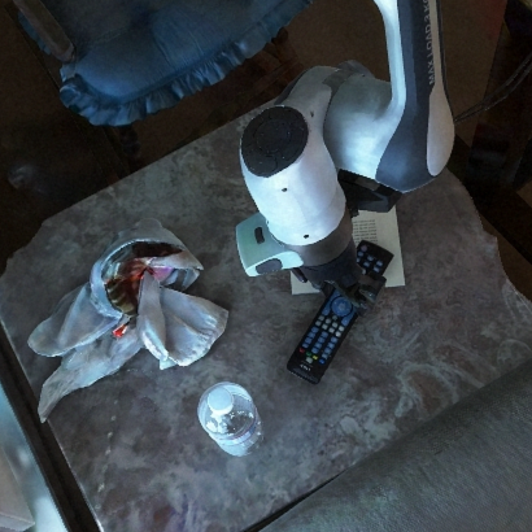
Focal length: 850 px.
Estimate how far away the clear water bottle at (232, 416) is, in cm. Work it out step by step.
Real span ≈ 6.3 cm
Edge pixels: (211, 437), (252, 399)
Span in pixels = sqrt((252 - 211)^2 + (437 - 399)^2) = 56 px
Depth = focal length * real span / span in pixels = 850 * 6.3 / 56 = 95.6 cm
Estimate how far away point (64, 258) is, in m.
1.205
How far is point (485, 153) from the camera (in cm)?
149.9
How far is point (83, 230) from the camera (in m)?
1.216
